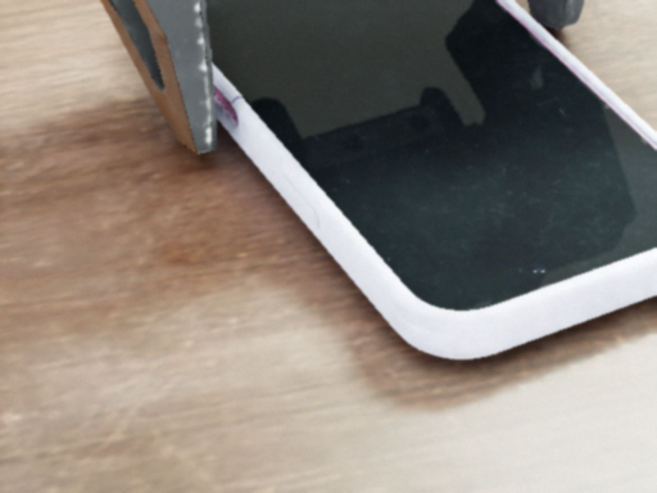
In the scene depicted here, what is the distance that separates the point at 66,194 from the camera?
52.4cm

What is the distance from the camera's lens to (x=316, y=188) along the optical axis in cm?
50.0

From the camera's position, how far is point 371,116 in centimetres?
52.2

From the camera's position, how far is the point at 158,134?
1.772 ft

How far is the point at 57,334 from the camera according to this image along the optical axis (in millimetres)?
488

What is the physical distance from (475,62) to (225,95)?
2.24 inches

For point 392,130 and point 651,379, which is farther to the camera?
point 392,130

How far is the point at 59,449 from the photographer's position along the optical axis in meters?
0.462

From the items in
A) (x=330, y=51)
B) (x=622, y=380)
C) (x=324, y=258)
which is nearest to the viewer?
(x=622, y=380)

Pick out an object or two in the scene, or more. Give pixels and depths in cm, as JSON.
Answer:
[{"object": "lavender phone case", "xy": [308, 203], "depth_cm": 50.2}]

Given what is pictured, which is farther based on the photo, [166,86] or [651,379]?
[166,86]

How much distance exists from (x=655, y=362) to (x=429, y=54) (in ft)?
0.331

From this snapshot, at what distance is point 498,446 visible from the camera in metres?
0.460

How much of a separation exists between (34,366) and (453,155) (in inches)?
3.94

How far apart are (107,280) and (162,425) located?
0.152 feet

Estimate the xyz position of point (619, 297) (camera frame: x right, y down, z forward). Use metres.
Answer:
(0.058, 0.010, 0.483)

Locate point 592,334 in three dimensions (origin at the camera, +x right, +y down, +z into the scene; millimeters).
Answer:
(53, 18, 484)

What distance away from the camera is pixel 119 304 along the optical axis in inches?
19.48
